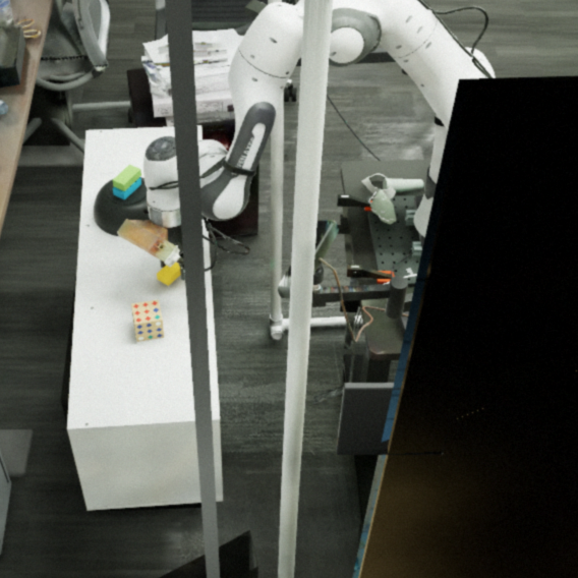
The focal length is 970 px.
<question>Along the viewing direction, how far away is the light wood cube at pixel (150,322) (m)? Leave out the unit.</question>
<answer>1.97</answer>
<question>With the point at (547,129) as zero, what's the depth of the dark carton at pixel (0,64) (m)? Leave out the unit.</question>
<answer>1.97</answer>
<question>Tell me how far into the scene the point at (318,40) sits, measured from the camera. Use m. Leave out the unit.</question>
<answer>1.17</answer>
